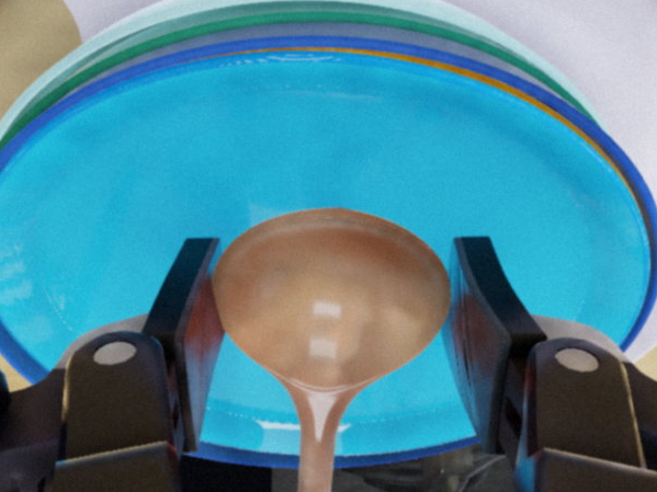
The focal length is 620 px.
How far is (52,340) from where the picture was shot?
0.627ft

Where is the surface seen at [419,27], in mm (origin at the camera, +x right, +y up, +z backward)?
(17, 42, -120)

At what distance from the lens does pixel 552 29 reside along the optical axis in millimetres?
154

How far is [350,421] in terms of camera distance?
23.8cm

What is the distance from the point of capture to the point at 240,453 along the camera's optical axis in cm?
24.1

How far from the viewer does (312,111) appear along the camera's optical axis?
0.129 metres

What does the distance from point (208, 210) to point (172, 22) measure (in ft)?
0.146

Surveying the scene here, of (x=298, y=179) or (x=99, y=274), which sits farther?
(x=99, y=274)

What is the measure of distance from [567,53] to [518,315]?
3.71 inches

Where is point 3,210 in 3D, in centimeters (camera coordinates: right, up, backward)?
(-7.6, 0.8, -14.5)

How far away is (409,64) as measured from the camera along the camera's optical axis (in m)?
0.112

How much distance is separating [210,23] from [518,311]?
76 millimetres

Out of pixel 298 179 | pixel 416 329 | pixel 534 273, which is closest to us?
pixel 416 329

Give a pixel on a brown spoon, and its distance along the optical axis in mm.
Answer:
(329, 313), 131 mm

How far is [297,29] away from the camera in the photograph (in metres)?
0.113

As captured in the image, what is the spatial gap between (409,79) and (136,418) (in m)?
0.078

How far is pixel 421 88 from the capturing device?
0.120 meters
